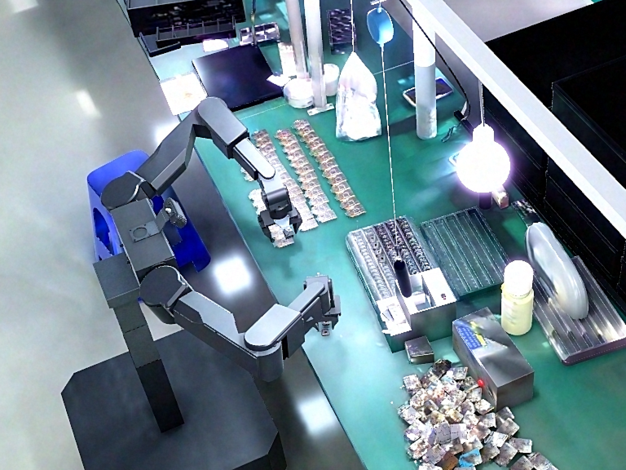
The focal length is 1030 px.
8 m — is the white pipe post near x=429, y=120 closer than that to the camera? Return a boolean.
True
Camera distance of the white plastic bag near x=358, y=77? [metres] Roughly is fine.
In this image, the depth of the white plastic bag near x=358, y=77 is roughly 3.2 m.
Which sits in front relative to the camera, the point at x=172, y=345 or the point at x=571, y=100?
Between the point at x=172, y=345 and the point at x=571, y=100, the one more in the foreground is the point at x=571, y=100.
